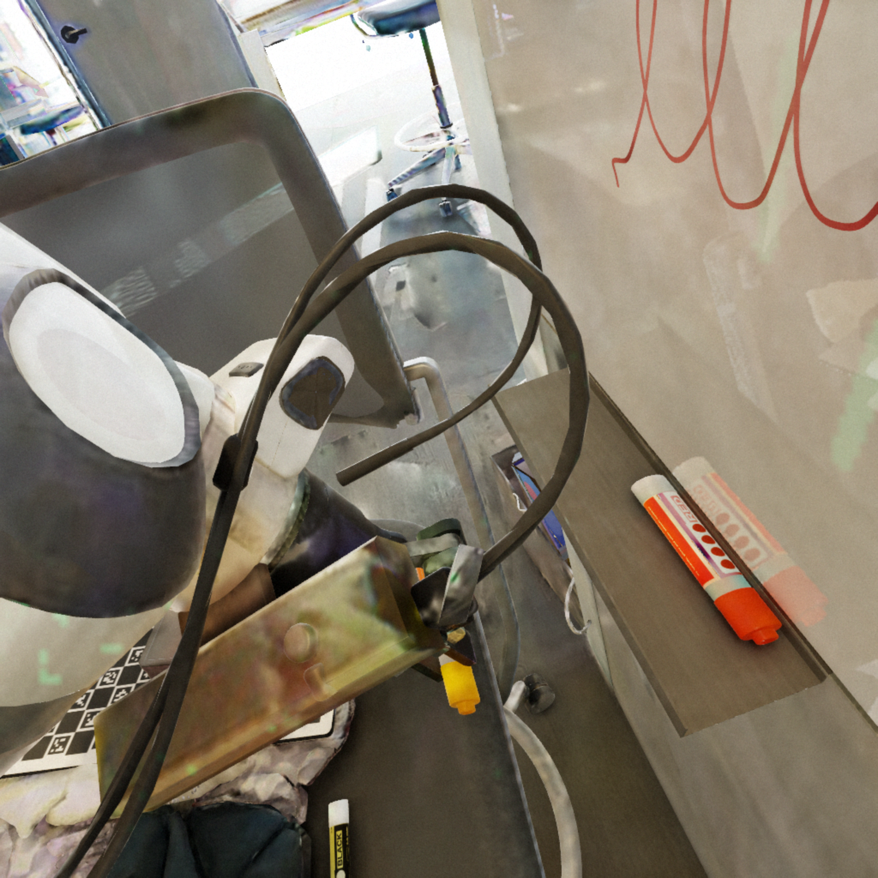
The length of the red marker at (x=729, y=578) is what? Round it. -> 0.09m
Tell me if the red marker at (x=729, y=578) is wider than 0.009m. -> yes
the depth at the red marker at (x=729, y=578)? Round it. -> 0.36m
